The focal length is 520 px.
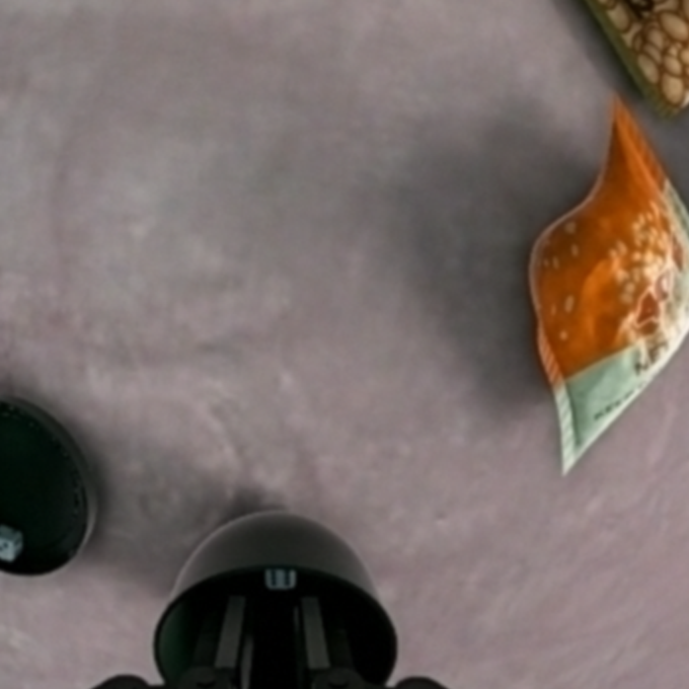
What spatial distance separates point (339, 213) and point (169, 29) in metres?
0.106

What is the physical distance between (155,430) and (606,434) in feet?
0.654

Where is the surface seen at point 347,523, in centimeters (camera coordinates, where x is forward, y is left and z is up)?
(21.3, -0.3, -7.6)

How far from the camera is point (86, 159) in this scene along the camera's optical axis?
181mm

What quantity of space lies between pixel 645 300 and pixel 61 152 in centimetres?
23.4

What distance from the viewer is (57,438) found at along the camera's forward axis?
18.0 cm

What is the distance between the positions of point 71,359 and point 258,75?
138 mm

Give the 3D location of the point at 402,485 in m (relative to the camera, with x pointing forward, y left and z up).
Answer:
(0.214, -0.025, -0.059)

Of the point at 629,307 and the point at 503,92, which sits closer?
the point at 629,307

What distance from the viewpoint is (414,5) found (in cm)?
19.0

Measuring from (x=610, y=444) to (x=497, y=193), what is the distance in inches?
5.06

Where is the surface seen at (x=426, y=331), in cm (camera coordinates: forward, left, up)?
(20.7, -3.3, 0.5)

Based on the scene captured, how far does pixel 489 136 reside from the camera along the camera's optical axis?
0.201m

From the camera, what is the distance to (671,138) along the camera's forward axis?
21.3 cm

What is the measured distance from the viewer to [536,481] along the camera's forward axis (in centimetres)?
22.2

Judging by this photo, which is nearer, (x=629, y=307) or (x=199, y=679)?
(x=199, y=679)

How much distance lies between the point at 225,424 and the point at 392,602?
113mm

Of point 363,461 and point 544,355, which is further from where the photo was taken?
point 363,461

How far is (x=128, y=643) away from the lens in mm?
209

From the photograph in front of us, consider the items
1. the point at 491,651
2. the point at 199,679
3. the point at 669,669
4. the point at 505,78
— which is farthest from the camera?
the point at 669,669

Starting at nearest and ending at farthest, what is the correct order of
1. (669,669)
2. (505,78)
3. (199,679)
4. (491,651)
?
1. (199,679)
2. (505,78)
3. (491,651)
4. (669,669)

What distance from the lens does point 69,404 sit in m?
0.193

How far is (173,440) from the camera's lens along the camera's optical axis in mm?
200
